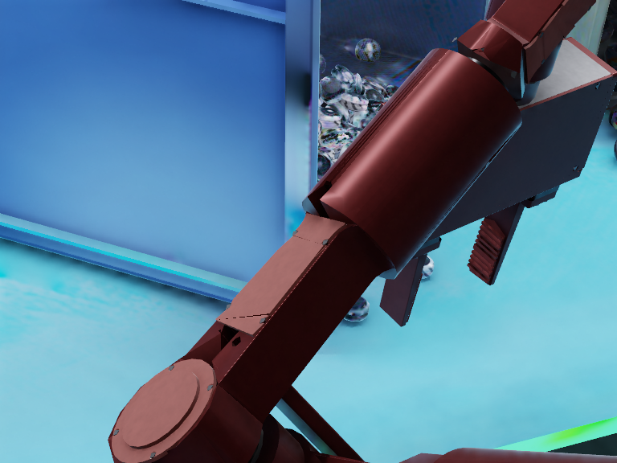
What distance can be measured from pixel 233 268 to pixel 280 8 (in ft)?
0.668

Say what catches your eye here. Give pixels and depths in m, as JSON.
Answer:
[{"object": "loose hub", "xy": [348, 102], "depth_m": 1.299}]

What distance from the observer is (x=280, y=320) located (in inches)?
29.78

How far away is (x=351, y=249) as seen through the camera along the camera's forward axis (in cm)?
77.4

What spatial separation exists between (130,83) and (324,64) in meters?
0.377

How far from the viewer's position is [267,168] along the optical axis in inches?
41.48

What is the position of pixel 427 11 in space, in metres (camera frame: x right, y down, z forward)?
(0.105, -0.194, 1.420)

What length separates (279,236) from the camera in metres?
1.079

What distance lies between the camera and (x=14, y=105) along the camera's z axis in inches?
43.37

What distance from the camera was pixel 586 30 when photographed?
1.380 meters

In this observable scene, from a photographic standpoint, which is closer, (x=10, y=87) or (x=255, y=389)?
(x=255, y=389)

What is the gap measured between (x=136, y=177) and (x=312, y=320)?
0.360 meters

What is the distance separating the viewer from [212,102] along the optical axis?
3.419 ft

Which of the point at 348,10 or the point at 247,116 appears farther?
the point at 348,10

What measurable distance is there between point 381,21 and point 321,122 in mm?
200

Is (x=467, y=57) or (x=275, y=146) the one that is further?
(x=275, y=146)

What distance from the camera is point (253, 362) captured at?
2.463 ft

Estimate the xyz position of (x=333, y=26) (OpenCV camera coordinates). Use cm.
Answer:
(2.2, -18.6, 146.1)
